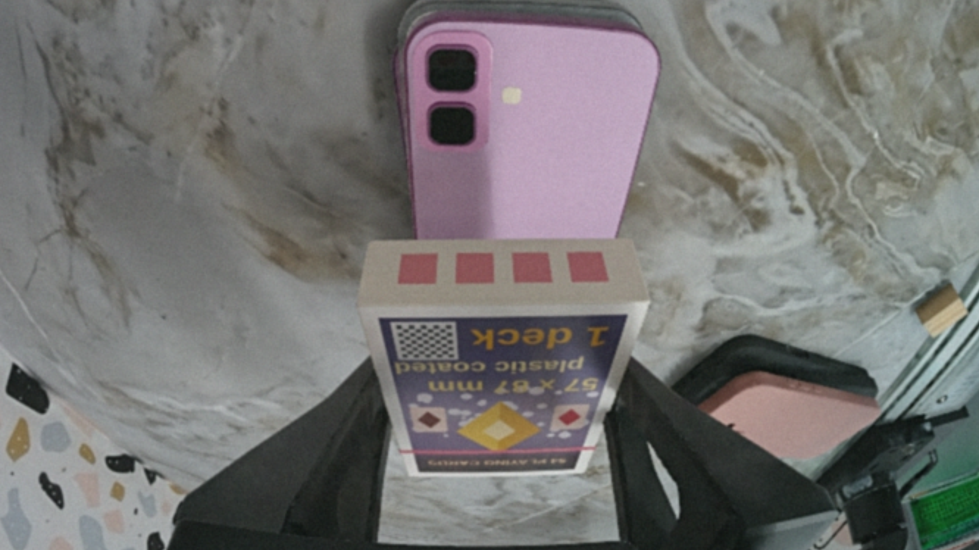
> How far is the phone @ [534, 91] from me, looking through this camera? Report lengths in centimeters. Format: JSON
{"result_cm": 14.0}
> The phone @ [534, 91], left or right of the fingertips, and how much? Report lengths in centimeters. Format: JSON Count right as positive.
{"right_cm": 1.0}
